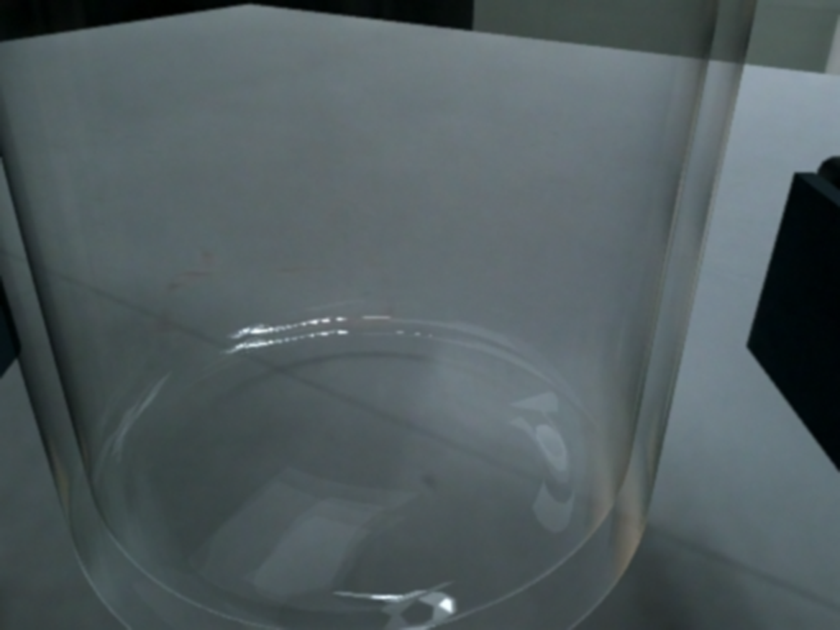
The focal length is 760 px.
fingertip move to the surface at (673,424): right 4 cm, down 4 cm, forward 2 cm
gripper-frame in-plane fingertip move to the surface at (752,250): right 8 cm, down 4 cm
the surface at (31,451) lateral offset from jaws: left 5 cm
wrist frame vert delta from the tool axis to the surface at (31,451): down 4 cm
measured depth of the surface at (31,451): 11 cm
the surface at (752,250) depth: 17 cm
